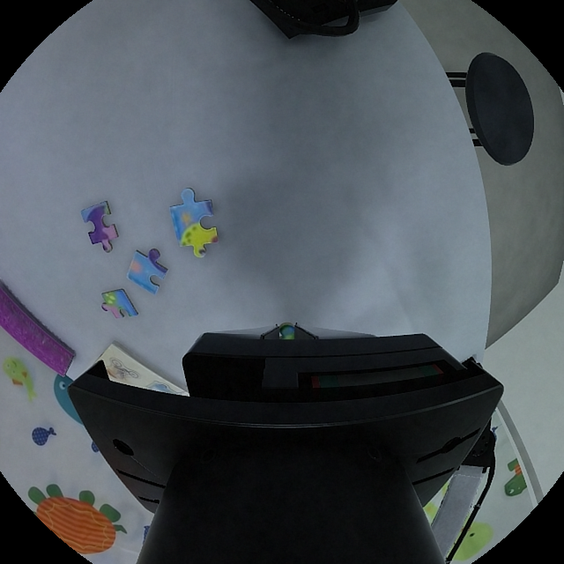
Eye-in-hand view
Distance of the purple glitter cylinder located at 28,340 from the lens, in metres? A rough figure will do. Roughly 0.16 metres.
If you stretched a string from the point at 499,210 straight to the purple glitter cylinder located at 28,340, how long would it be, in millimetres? That's roughly 1783 millimetres.
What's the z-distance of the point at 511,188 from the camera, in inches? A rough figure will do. About 31 inches from the camera.
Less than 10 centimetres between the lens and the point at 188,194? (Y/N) N.
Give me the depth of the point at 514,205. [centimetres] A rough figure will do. I'd say 86 centimetres.
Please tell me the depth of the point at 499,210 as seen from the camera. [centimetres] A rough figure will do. It's roughly 88 centimetres from the lens.
